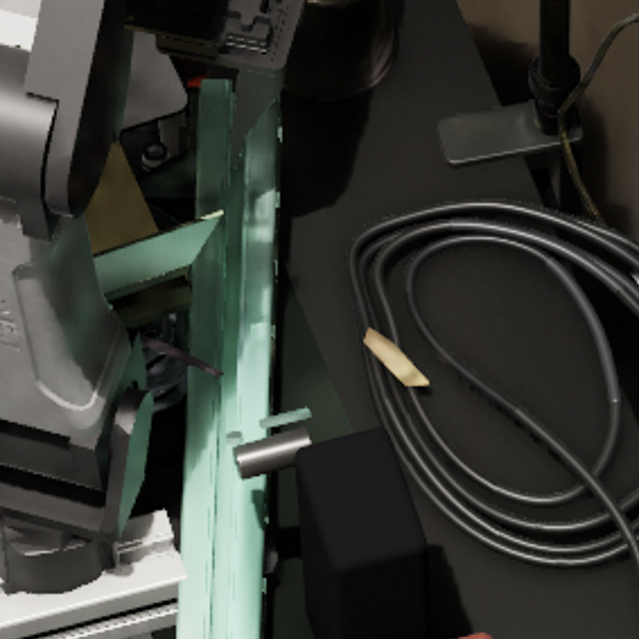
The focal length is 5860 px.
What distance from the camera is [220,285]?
277.8 cm

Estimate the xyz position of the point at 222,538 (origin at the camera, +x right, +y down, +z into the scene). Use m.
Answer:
(-0.045, 0.101, 2.714)

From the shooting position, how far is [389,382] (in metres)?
2.796

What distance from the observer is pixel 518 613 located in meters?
2.732

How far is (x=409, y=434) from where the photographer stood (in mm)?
2775

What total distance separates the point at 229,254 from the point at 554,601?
23.3 cm

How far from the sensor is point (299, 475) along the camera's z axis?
2.606 m

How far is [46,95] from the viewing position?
2.371m

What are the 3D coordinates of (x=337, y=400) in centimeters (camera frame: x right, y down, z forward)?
(0.9, 3.9, 278.7)

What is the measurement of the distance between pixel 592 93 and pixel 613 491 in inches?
40.13

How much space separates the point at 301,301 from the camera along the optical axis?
2832 mm

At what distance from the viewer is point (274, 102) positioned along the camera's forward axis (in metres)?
2.834

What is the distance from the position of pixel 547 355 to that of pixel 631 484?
83 millimetres

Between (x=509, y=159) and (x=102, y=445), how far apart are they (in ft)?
1.165
